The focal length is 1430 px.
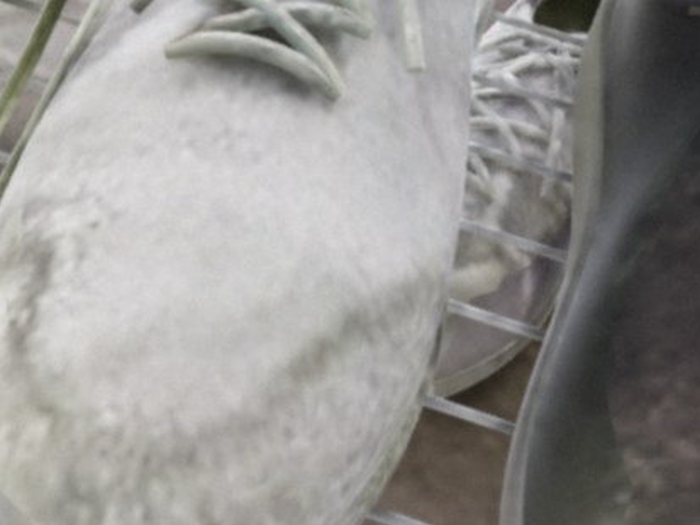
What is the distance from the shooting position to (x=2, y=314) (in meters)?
0.254

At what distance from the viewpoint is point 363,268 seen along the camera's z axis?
270 mm

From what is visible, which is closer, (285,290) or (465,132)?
(285,290)

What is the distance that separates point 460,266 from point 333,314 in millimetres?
231

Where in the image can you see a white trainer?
(168,376)

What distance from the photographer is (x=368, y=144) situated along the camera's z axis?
28.1cm

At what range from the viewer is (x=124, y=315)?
0.249 meters

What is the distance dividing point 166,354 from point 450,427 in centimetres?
27.6

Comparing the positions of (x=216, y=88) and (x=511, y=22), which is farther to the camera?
(x=511, y=22)

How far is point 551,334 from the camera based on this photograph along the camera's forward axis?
12.66 inches

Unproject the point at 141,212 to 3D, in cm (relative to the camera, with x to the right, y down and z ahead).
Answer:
(-3.8, -0.9, 26.1)

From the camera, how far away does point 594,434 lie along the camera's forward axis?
27.0 centimetres

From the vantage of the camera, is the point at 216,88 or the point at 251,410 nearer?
the point at 251,410

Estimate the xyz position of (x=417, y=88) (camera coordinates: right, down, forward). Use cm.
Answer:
(1.4, -3.6, 29.5)

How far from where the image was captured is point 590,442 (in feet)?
0.886

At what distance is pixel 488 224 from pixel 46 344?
0.274 meters

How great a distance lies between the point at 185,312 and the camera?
251 millimetres

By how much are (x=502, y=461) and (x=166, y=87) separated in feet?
0.872
